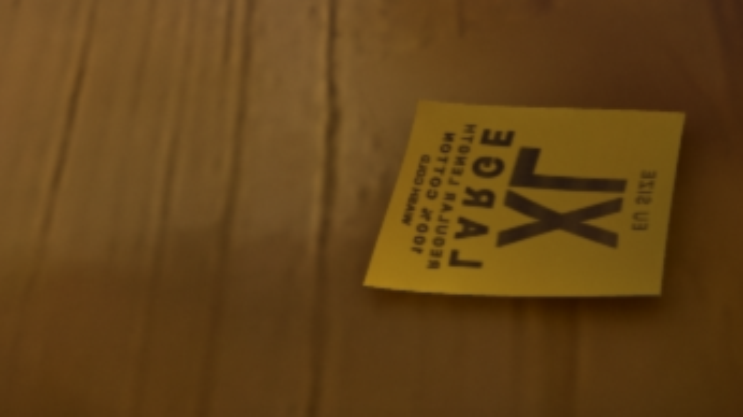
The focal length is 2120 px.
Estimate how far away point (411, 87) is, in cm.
30.8
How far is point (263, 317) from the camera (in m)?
0.270
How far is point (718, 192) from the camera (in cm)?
28.6
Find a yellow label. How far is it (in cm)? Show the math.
Pixel: (583, 224)
Edge pixels: (393, 195), (669, 209)
Span in the image = √((669 - 393)² + (209 - 195)²) = 276 px
Actual span ≈ 3.7 cm
Depth = focal length · actual span / span in the image = 2120 · 3.7 / 276 = 28.4 cm
